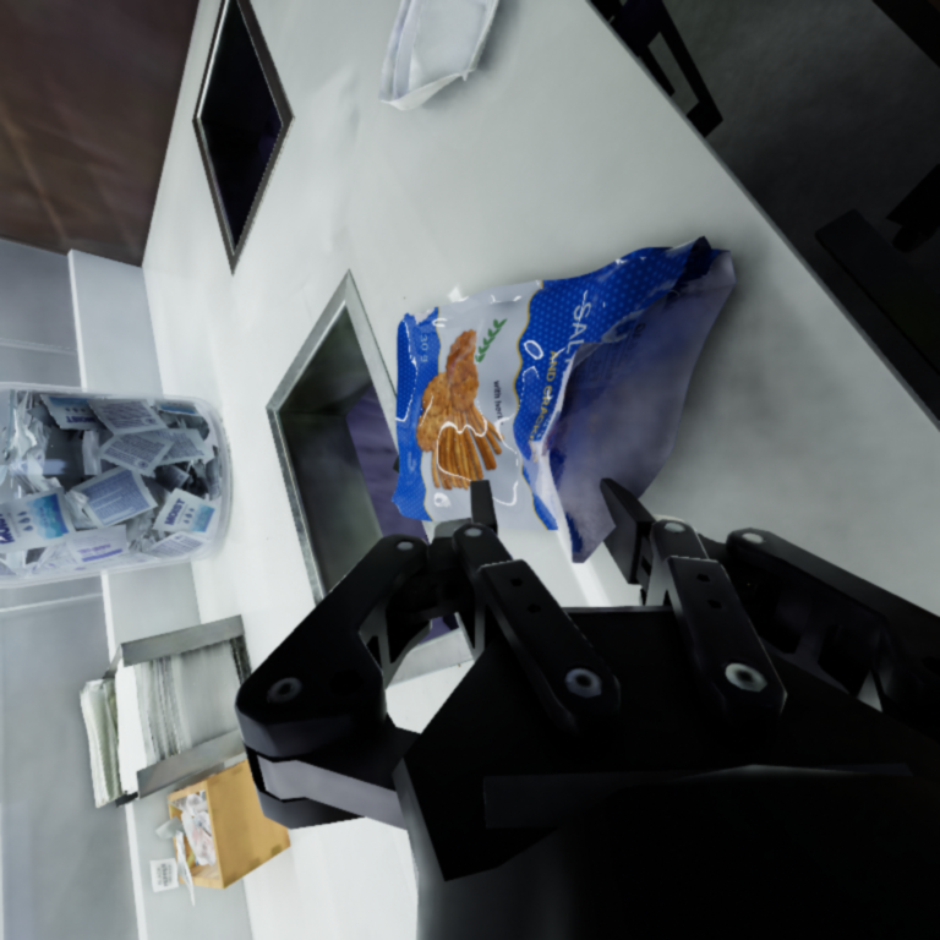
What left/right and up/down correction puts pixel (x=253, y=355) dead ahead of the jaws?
Shift it 249 mm left and 16 mm up.
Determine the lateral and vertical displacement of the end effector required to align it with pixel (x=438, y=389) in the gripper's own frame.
Roughly 42 mm left and 25 mm up.
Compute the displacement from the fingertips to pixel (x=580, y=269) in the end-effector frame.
It needs 25 mm right, 85 mm up and 67 mm forward.
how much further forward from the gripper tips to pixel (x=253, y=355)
Pixel (x=253, y=355): 340 mm.
